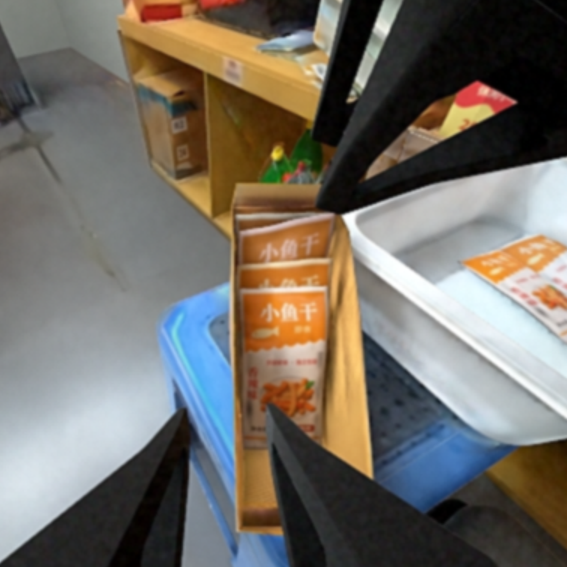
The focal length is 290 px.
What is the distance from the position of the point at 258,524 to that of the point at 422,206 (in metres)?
0.324

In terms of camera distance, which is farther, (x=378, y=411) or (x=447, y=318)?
(x=378, y=411)

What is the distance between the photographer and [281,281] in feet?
0.700

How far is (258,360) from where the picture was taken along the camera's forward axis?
0.645ft

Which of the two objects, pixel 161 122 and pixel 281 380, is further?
pixel 161 122

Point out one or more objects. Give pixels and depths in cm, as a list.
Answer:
- orange snack packet (296,242): 21.5 cm

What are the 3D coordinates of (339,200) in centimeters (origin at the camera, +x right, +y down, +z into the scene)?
(1.7, -2.7, 13.3)

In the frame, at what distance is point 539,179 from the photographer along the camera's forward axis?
44.7 centimetres

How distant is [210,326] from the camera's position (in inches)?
11.18

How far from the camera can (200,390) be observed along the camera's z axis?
9.10 inches

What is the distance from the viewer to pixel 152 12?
1057mm

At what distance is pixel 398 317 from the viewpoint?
24.9 cm

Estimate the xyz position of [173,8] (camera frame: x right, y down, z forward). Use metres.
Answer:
(-0.386, -0.819, 1.096)

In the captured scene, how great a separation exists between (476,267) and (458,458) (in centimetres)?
21.5

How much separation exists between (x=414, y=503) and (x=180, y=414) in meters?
0.199

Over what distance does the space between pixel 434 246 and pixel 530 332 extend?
130 mm

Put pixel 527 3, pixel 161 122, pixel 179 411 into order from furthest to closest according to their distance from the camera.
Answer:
pixel 161 122
pixel 179 411
pixel 527 3

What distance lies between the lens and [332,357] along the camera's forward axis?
0.211m
